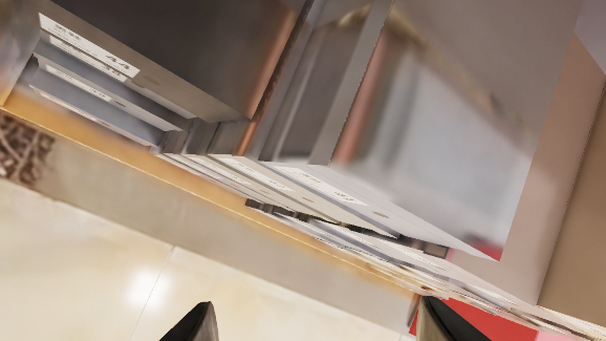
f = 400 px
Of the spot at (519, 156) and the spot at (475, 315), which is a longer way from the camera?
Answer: The farther one is the spot at (475, 315).
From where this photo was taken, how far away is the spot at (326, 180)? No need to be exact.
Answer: Somewhere near 13 in.
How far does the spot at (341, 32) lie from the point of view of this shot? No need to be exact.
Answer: 13 in.
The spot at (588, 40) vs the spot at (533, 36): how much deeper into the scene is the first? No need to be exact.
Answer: 22 in, approximately.
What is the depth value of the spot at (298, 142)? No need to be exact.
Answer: 12 in or so.
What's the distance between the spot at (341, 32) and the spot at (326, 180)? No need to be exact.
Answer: Approximately 5 in.
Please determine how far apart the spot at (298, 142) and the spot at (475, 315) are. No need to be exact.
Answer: Approximately 42 in.
